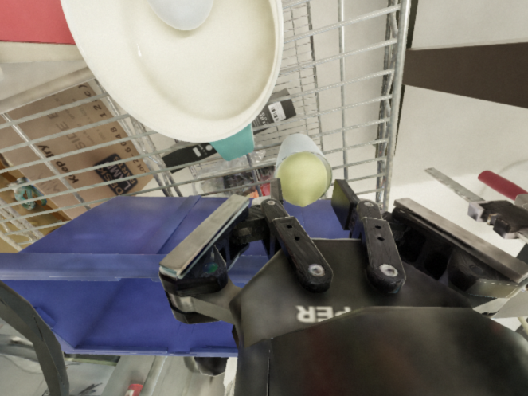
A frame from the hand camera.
Q1. quick check: the surface at (474,213) left or right of the tool tip
A1. Right

